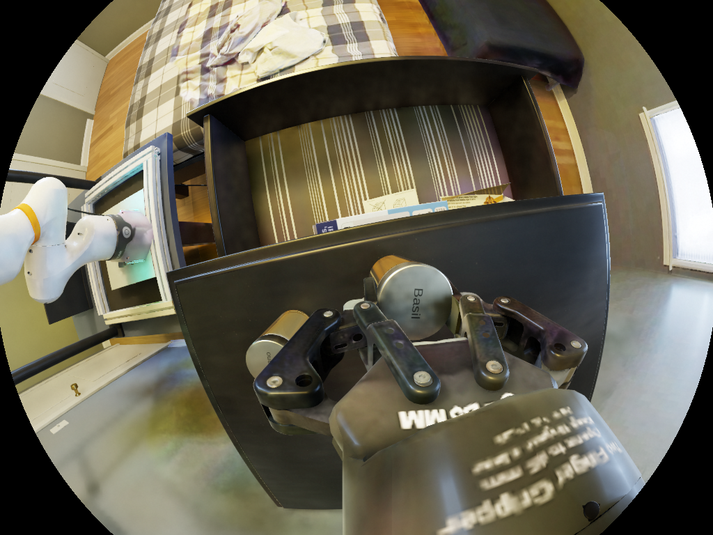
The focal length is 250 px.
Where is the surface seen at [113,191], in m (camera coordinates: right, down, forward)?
(-0.845, -0.263, 0.543)

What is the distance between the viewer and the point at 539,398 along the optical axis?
34 mm

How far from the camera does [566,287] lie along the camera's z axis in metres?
0.264

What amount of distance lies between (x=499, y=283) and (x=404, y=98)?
364 millimetres

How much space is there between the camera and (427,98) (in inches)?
15.31

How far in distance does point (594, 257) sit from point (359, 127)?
1.544ft

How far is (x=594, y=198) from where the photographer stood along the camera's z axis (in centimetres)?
25.3

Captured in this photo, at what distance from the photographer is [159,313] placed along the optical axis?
1.812ft

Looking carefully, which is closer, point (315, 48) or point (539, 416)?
point (539, 416)

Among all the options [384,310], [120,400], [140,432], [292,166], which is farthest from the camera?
[120,400]

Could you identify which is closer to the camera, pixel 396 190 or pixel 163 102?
pixel 396 190

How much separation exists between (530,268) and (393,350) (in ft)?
0.899

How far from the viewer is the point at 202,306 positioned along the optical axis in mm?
268

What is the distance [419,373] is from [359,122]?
47.3 centimetres

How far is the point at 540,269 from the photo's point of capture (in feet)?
0.857

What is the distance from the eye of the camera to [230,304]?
0.877ft

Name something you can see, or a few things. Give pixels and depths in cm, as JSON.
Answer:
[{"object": "crumpled cloth", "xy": [277, 57], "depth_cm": 68.3}]

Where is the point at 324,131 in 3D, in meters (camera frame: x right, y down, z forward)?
(-0.061, -0.262, 0.428)
